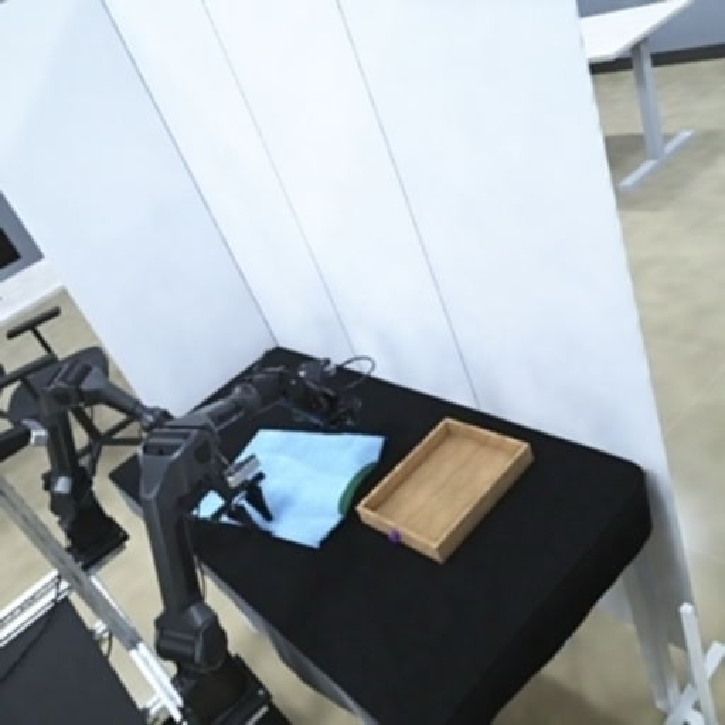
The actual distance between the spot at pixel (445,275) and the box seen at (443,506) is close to forty-three centimetres.
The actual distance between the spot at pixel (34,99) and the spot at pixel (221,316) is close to seventy centimetres.
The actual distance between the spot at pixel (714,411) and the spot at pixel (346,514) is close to one hundred forty-five centimetres.
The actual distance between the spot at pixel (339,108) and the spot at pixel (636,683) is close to one hundred forty-three centimetres.
